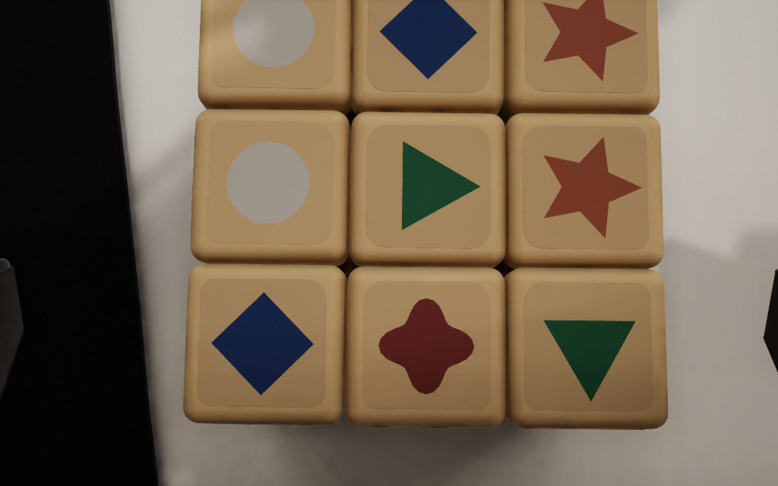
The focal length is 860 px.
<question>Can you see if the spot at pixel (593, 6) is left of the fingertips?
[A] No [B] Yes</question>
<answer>A</answer>
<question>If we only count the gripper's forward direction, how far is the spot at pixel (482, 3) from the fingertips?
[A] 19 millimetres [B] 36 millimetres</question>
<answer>A</answer>
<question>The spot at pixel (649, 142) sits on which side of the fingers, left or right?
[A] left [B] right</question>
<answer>B</answer>
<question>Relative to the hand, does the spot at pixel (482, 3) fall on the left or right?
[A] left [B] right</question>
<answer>B</answer>
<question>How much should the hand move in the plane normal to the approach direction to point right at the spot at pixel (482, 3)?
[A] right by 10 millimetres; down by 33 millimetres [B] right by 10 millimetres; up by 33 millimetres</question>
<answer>B</answer>
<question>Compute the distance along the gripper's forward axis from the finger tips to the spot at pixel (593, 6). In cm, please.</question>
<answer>1.9 centimetres</answer>
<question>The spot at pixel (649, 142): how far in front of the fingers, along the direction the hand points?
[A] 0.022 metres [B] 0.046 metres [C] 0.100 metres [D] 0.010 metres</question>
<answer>D</answer>
